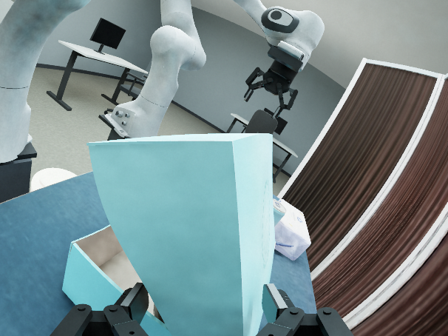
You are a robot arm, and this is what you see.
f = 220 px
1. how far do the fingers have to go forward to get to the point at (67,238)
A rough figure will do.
12 cm.
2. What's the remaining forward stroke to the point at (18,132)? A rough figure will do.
15 cm.
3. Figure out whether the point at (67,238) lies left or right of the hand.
Left.
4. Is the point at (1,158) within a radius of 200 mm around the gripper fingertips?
No.
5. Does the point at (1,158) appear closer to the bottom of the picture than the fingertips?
No.
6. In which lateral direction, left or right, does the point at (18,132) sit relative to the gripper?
Left.
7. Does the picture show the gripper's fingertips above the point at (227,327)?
Yes.
